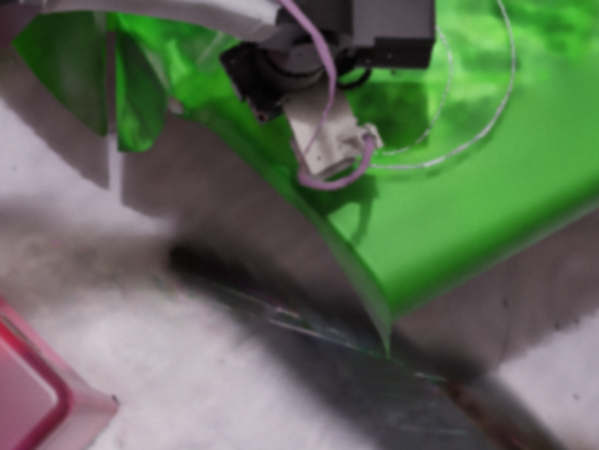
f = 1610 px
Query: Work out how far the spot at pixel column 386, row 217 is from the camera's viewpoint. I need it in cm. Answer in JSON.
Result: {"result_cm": 145}
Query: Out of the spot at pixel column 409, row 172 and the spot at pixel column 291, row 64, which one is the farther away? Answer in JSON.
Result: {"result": "spot at pixel column 409, row 172"}
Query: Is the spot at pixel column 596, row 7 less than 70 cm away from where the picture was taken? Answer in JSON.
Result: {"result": false}
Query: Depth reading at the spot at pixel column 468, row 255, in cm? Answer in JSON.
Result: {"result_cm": 145}
